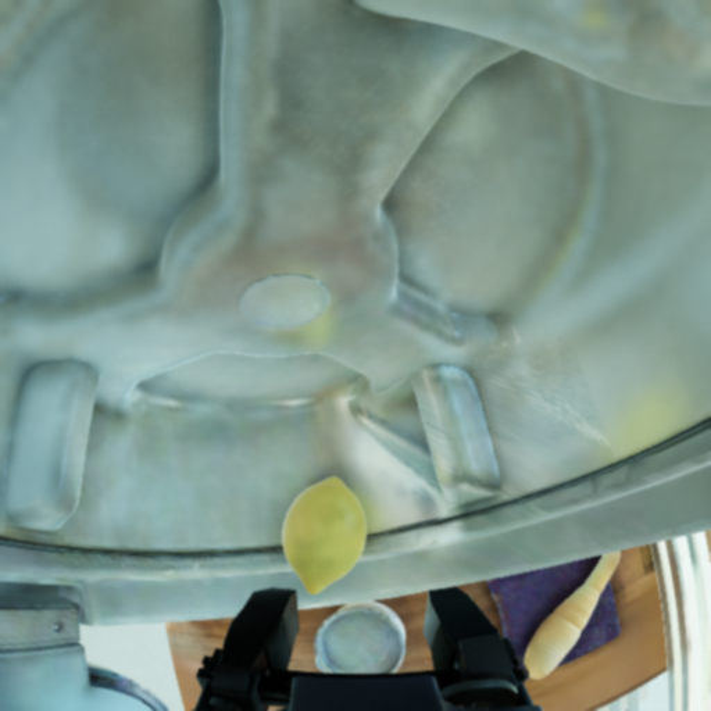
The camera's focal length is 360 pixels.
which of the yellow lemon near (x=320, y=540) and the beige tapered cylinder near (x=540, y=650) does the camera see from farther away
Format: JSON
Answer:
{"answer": "beige tapered cylinder"}
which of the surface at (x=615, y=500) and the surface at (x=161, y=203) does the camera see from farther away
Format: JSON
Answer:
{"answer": "surface at (x=615, y=500)"}
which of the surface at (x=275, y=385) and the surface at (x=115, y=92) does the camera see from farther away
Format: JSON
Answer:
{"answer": "surface at (x=275, y=385)"}
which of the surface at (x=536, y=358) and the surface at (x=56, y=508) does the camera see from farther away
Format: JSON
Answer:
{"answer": "surface at (x=536, y=358)"}
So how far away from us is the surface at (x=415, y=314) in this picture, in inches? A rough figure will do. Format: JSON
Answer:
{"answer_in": 5}
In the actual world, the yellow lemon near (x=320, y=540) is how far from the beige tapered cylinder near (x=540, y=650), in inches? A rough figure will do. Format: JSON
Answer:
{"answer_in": 8}
